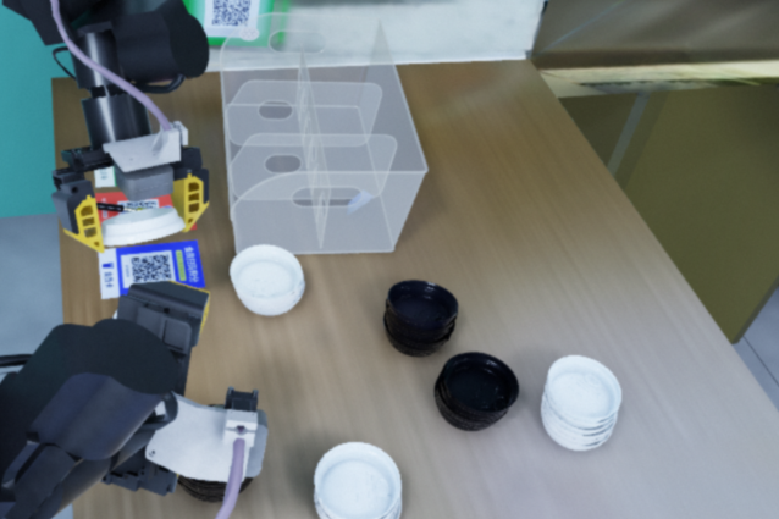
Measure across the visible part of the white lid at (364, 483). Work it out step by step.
Actual span ~ 8.2 cm
Opposite edges: (315, 483), (400, 483)
Span in the image = 400 - 315 = 85 px
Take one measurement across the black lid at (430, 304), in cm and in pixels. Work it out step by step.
Actual span ~ 8.0 cm
Opposite edges: (389, 304), (457, 304)
Span in the image = 457 - 389 = 68 px
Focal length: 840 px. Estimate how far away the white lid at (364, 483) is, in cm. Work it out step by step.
Distance from the camera = focal length * actual span / span in the image = 840 * 8.2 / 85 = 81.0 cm
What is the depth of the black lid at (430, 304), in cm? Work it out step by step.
Distance from the camera = focal length * actual span / span in the image = 840 * 8.0 / 68 = 98.8 cm
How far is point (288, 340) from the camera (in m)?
0.972
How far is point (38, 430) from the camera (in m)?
0.453
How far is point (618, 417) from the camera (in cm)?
97.0
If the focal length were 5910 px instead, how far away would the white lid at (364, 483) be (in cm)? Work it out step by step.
Distance from the camera = focal length * actual span / span in the image = 5910 * 8.2 / 85 = 570.1 cm
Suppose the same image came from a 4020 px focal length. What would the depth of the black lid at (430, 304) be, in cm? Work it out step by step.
Distance from the camera = focal length * actual span / span in the image = 4020 * 8.0 / 68 = 472.9 cm
